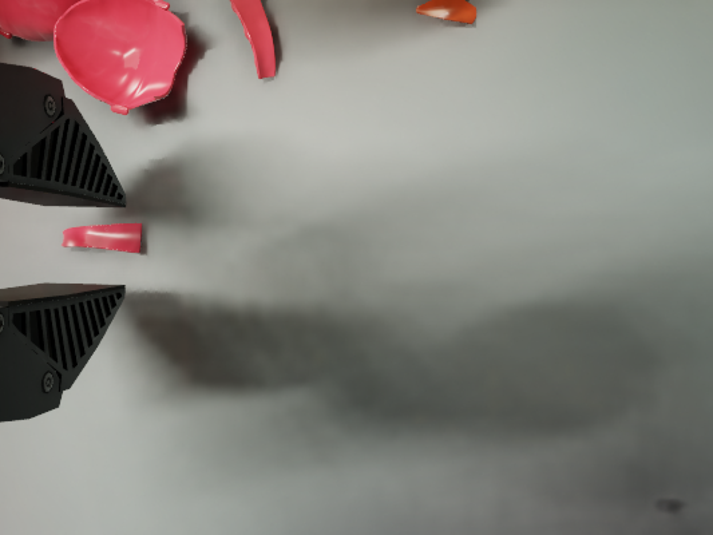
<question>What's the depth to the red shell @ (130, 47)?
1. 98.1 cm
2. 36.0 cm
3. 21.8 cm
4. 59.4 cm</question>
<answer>3</answer>
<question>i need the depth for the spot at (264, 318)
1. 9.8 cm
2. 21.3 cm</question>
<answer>2</answer>
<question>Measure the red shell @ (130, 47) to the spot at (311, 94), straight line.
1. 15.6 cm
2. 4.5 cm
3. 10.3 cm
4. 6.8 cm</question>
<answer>4</answer>
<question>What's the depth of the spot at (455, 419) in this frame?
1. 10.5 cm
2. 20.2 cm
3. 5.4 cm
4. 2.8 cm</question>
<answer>2</answer>
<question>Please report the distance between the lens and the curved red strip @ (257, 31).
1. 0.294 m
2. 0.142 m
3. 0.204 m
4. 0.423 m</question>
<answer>3</answer>
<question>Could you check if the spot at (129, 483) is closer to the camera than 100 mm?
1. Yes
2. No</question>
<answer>2</answer>
